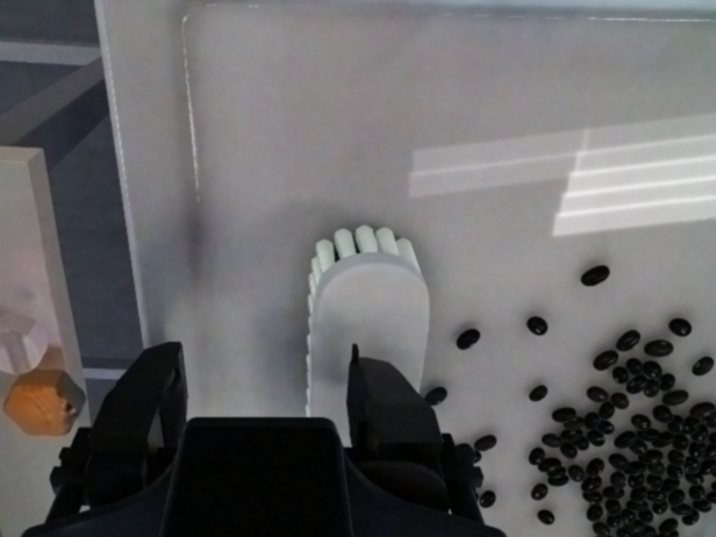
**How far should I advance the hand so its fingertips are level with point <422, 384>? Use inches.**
1.5 inches.

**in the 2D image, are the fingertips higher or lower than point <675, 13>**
Lower.

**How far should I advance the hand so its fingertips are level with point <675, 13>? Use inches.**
1.4 inches.

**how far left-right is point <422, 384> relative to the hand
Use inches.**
2.3 inches right.

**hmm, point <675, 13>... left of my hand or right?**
Right.

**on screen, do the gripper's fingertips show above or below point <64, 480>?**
Above.

